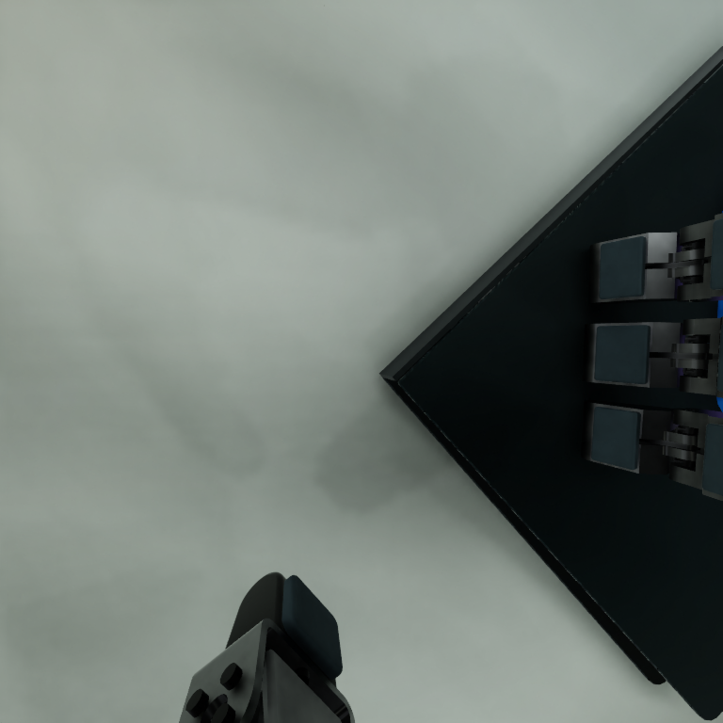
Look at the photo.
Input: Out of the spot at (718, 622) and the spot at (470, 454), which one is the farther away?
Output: the spot at (718, 622)
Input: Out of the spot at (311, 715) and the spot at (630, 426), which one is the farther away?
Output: the spot at (630, 426)
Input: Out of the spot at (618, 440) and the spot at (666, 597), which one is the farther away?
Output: the spot at (666, 597)
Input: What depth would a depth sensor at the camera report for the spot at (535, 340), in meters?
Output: approx. 0.163 m
